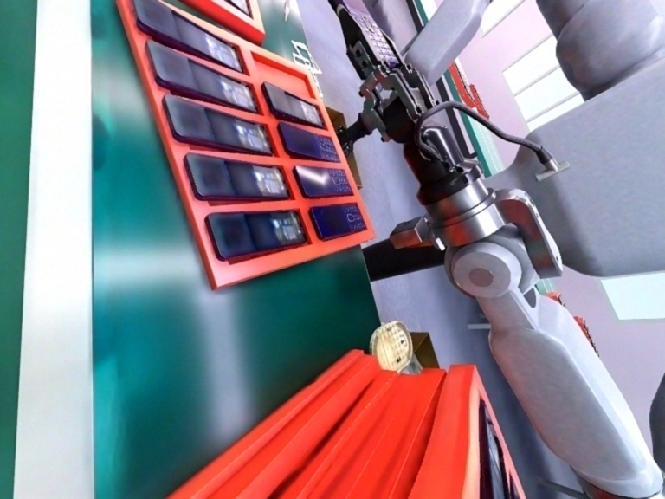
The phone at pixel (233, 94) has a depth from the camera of 302 millimetres.
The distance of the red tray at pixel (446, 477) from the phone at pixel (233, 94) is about 458 millimetres.
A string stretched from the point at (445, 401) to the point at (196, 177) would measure 338 millimetres.
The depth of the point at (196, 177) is 222 millimetres.
